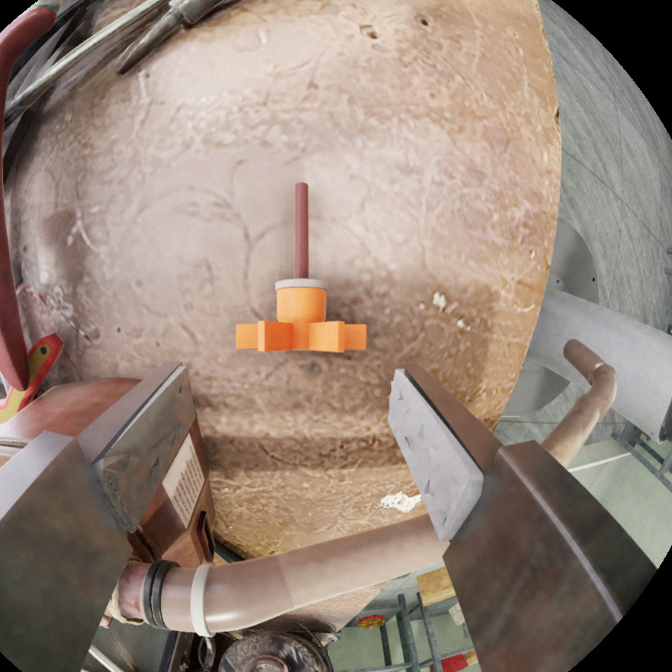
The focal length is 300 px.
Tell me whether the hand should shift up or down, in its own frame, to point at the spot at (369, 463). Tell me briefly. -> You'd move down.
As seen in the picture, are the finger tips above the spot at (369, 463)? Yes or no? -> Yes.
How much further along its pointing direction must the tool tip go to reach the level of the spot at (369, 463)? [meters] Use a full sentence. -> Only counting the approach direction, the spot at (369, 463) is forward of the fingertip plane by 0.026 m.
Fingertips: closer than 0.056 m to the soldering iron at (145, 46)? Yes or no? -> No.
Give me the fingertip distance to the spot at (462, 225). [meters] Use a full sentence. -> The distance separating the spot at (462, 225) from the fingertips is 0.075 m.
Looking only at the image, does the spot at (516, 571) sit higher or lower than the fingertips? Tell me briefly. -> The spot at (516, 571) is lower in the image.
